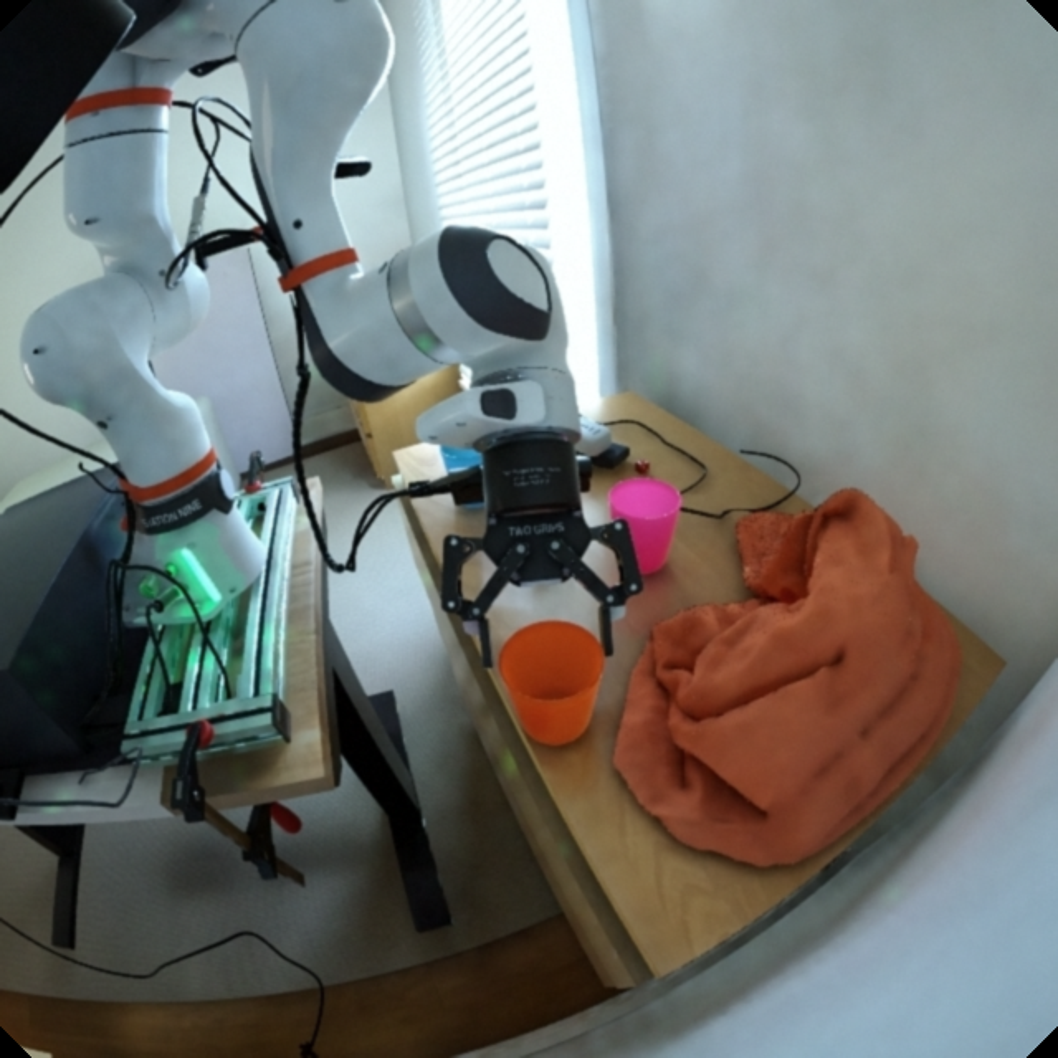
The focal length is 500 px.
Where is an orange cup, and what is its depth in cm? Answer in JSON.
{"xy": [562, 703], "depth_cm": 32.4}
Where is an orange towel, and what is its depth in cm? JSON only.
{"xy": [769, 741], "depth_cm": 28.7}
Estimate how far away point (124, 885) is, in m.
0.79
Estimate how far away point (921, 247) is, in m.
0.35
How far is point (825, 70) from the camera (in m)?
0.33
